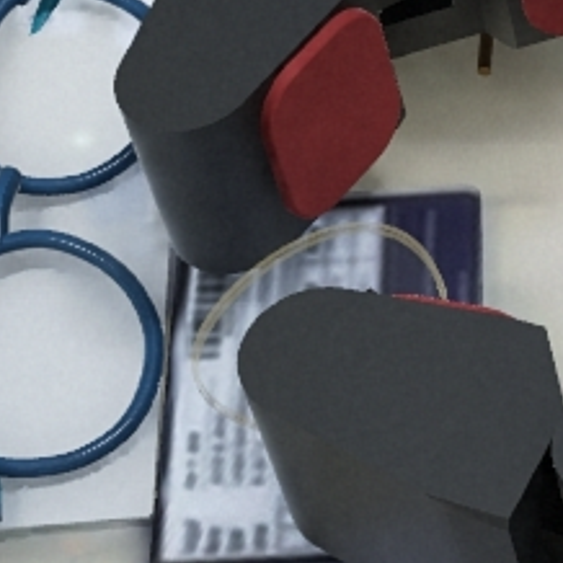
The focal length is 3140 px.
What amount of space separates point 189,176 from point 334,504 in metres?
0.069

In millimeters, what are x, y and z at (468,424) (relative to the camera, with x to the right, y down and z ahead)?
(28, 21, 464)

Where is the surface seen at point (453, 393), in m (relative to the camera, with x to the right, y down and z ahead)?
(0.026, 0.017, 0.469)

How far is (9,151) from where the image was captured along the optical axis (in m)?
0.584

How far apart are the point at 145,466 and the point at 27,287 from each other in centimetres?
4.8

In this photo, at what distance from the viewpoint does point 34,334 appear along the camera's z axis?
1.818 feet

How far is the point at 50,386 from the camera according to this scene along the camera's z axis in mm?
546

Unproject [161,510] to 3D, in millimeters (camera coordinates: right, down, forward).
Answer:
(-20, 38, 521)

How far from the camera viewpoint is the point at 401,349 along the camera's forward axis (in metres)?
0.476

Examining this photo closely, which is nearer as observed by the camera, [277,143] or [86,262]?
[277,143]

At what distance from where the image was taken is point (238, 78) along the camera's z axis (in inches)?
20.42

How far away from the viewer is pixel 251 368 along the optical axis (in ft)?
1.575

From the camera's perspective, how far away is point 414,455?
46.3 cm

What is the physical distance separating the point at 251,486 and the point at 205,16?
0.079 m

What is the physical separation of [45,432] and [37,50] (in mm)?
93

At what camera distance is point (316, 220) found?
56.2 cm

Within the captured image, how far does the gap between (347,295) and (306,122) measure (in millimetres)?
52

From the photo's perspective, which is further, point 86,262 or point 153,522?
point 86,262

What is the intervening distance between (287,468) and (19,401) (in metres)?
0.075

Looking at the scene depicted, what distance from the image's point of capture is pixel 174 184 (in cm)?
52.6
